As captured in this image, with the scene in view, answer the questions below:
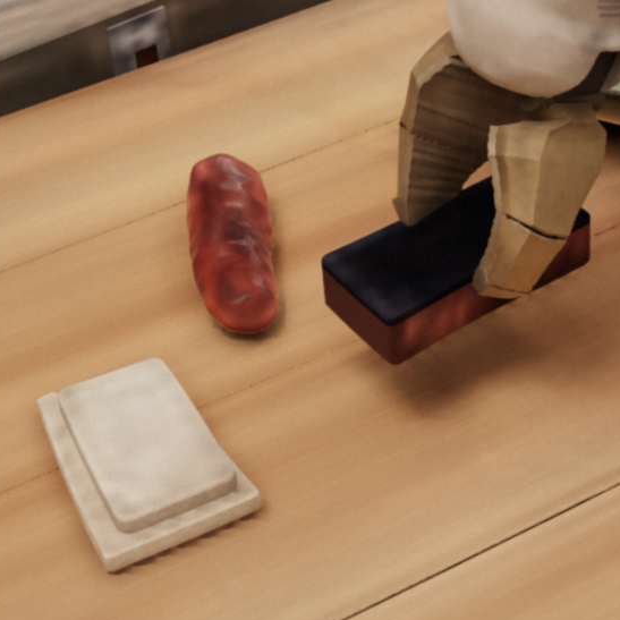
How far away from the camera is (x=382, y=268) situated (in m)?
0.802

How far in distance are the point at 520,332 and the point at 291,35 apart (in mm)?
330

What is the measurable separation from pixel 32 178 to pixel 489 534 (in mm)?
383

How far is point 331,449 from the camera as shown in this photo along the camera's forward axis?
80.5 centimetres

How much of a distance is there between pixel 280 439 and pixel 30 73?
48.9 centimetres

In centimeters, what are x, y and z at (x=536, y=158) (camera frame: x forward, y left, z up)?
(75.7, -10.0, 6.7)

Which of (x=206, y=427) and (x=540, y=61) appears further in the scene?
(x=206, y=427)

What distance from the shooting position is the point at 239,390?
0.842 metres

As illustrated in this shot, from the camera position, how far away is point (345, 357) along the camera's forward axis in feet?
2.804

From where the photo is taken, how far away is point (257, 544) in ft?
2.499

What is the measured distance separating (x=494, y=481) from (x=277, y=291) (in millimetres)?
166

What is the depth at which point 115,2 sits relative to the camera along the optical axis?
1.242 meters

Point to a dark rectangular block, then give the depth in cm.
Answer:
(429, 294), 78.5 cm

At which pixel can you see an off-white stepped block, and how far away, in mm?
(127, 430), 796 mm

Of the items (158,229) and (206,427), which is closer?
(206,427)

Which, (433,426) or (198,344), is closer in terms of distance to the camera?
(433,426)

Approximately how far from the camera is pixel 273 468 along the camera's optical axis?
2.617 ft

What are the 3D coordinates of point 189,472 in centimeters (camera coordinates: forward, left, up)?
(77.1, 5.4, -7.2)

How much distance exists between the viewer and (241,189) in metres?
0.918
